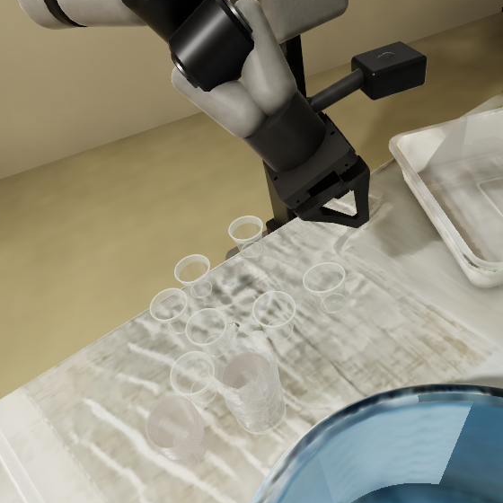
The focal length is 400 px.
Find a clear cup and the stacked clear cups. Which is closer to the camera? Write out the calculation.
Clear cup: pixel (251, 226), depth ≈ 55.6 cm
Stacked clear cups: pixel (251, 404), depth ≈ 33.1 cm
Comparison: 33.1 < 55.6
Closer: stacked clear cups
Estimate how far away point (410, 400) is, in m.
0.22
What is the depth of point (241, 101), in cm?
29.6
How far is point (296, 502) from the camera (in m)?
0.24
